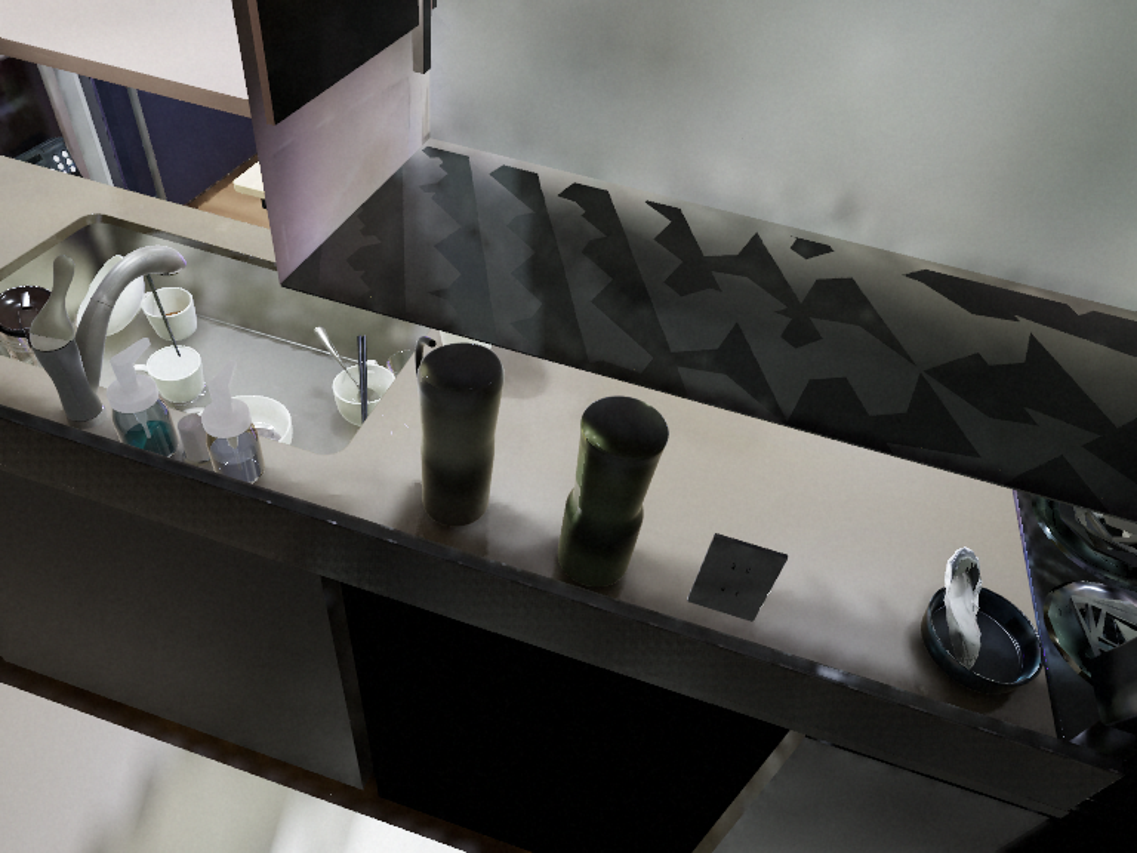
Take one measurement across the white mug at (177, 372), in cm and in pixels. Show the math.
Real size ~ 10.7 cm
Edges: (157, 351), (199, 396)
Size in pixels = sqrt((199 - 157)**2 + (396 - 351)**2) = 62 px
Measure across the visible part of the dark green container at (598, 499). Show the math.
Real size ~ 8.5 cm
Edges: (574, 480), (643, 502)
Size in pixels = sqrt((643 - 574)**2 + (502 - 480)**2) = 72 px
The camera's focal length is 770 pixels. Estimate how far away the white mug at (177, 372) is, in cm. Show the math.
Distance from the camera = focal length * real size / size in pixels = 770 * 10.7 / 62 = 132.9 cm
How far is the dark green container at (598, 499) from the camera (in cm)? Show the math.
Distance from the camera = focal length * real size / size in pixels = 770 * 8.5 / 72 = 90.9 cm
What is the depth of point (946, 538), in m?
1.139
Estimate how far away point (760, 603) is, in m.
0.776
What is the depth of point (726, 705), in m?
0.924
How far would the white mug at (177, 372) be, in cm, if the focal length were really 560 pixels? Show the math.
Distance from the camera = focal length * real size / size in pixels = 560 * 10.7 / 62 = 96.6 cm
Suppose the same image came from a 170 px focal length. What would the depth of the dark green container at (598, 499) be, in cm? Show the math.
Distance from the camera = focal length * real size / size in pixels = 170 * 8.5 / 72 = 20.1 cm
